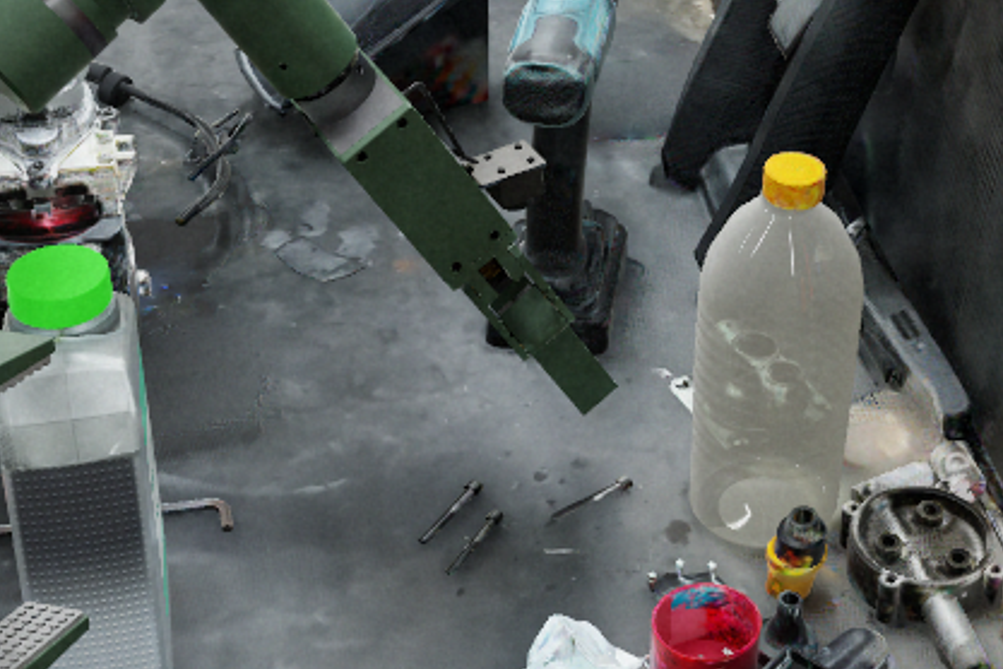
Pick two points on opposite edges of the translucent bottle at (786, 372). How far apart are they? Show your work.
Real span ~ 8.0 cm
Endpoints: (695, 362), (853, 380)
Span in pixels = sqrt((853 - 695)**2 + (380 - 362)**2) = 159 px
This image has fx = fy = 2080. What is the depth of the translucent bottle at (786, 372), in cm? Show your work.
Depth = focal length * real span / span in pixels = 2080 * 8.0 / 159 = 104.7 cm
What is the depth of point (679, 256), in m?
1.305
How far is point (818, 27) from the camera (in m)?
1.176
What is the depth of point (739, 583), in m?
1.061
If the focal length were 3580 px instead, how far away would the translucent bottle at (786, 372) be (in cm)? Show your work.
Depth = focal length * real span / span in pixels = 3580 * 8.0 / 159 = 180.1 cm
